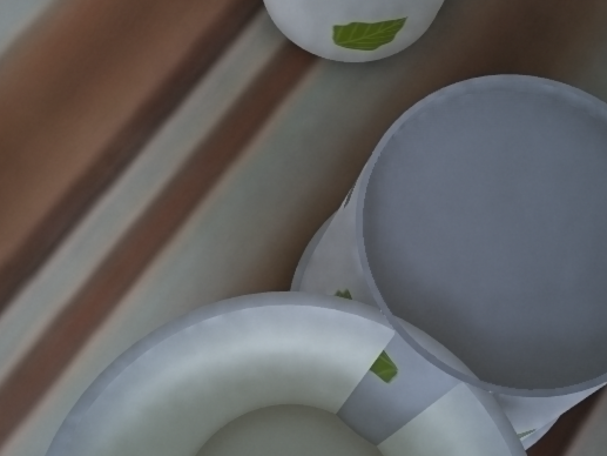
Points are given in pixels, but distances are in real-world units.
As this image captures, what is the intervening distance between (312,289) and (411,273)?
0.049 meters

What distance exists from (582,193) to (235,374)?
0.072 m

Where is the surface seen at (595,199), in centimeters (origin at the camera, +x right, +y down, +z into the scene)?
(4.7, -0.5, 13.6)

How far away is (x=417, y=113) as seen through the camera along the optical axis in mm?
137

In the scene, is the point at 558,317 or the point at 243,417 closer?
the point at 558,317

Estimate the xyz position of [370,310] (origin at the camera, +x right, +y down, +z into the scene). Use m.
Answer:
(0.010, 0.012, 0.126)

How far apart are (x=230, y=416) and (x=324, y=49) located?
98mm

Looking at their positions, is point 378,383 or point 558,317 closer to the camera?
point 558,317

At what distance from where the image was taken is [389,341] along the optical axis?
131 mm

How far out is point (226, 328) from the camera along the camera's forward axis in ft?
0.435

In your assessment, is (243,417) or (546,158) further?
(243,417)

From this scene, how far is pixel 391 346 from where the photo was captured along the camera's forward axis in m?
0.131

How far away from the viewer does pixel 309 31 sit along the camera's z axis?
0.706ft

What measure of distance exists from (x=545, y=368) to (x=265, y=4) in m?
0.137

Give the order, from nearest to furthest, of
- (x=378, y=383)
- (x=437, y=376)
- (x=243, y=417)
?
(x=437, y=376) < (x=378, y=383) < (x=243, y=417)

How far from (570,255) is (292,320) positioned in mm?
45

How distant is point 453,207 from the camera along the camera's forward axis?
0.135 metres

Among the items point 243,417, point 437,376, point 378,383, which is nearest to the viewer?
point 437,376

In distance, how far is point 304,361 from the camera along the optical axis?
159mm

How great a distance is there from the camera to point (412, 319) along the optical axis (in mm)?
130

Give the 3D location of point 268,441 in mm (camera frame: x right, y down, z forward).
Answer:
(-8, 49, 196)

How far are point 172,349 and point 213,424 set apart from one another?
0.064 m

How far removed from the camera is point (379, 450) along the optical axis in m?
0.196
